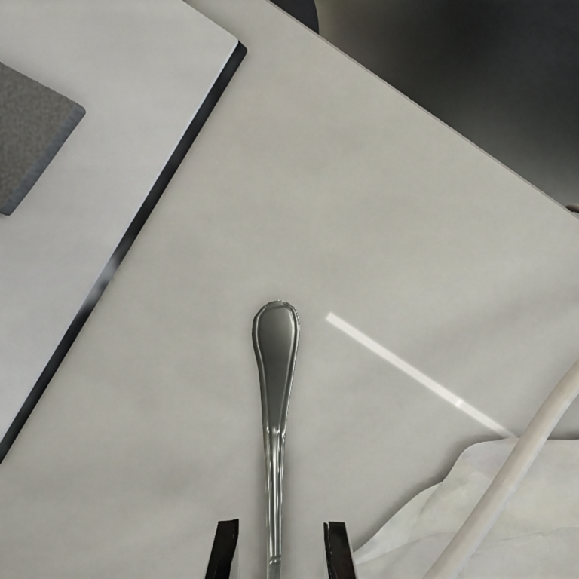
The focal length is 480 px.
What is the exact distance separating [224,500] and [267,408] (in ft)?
0.169

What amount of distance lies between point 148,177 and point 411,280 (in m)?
0.125

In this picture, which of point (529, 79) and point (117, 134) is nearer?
point (117, 134)

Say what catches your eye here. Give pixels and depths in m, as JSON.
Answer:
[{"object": "metal spoon", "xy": [277, 359], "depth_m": 0.221}, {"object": "white cable", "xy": [519, 459], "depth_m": 0.174}]

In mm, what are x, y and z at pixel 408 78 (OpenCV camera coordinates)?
(256, -453, 1029)

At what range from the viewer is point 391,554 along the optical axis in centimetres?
23.1

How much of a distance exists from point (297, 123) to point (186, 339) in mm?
109

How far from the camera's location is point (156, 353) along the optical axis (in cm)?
22.3

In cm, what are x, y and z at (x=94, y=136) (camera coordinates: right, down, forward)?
(-8.3, -6.6, 20.5)

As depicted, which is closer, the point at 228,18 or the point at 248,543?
the point at 228,18

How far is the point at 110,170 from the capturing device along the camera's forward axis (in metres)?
0.207

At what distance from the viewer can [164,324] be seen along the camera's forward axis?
22.1 centimetres

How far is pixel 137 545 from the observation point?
23.5 cm

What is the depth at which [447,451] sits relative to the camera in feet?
0.753

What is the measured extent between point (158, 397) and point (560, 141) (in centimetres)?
111.4

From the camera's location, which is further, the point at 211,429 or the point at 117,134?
the point at 211,429

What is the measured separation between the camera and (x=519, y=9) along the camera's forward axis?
101.2 centimetres

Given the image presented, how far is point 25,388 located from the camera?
0.219 metres
